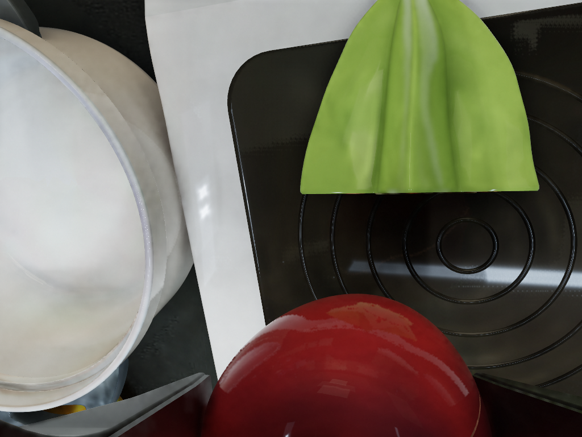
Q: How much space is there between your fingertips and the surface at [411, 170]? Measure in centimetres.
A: 4.9 centimetres
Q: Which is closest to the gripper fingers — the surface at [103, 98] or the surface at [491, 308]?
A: the surface at [491, 308]
